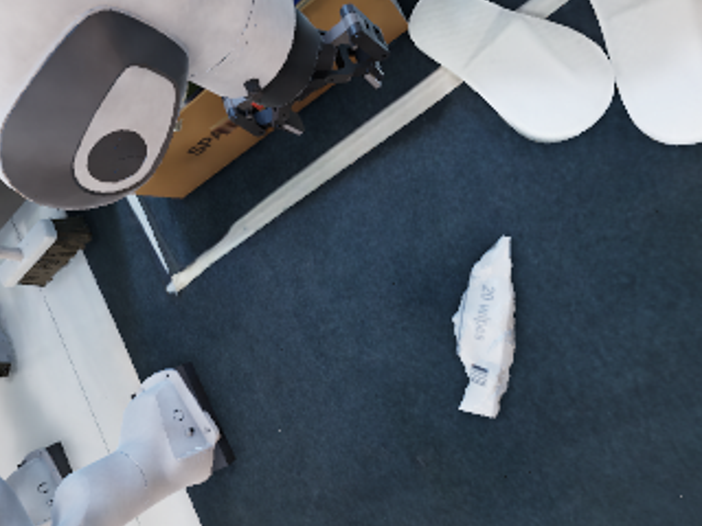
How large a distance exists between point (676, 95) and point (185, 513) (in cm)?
104.5

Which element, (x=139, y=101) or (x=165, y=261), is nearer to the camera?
(x=139, y=101)

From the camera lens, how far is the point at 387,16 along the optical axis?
0.564 meters

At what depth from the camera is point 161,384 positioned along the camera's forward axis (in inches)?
31.08

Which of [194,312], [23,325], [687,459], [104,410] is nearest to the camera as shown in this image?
[687,459]

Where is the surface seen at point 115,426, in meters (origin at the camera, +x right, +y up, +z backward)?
(-0.524, -0.362, -0.921)

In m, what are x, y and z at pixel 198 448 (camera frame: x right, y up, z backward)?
(-0.274, -0.330, -0.748)

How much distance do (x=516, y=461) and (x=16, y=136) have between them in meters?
0.638

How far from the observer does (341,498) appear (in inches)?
27.67

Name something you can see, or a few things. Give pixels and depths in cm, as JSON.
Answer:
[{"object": "crumpled white wrapper", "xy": [483, 327], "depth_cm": 57.7}, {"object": "white slipper", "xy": [542, 97], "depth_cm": 54.9}]

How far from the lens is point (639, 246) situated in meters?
0.524

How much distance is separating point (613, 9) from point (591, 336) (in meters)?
0.380

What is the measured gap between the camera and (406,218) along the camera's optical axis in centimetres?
63.1

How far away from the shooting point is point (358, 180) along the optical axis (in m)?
0.656

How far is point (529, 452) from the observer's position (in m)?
0.584

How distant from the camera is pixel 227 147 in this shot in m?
0.697

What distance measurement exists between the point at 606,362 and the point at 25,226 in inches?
47.37
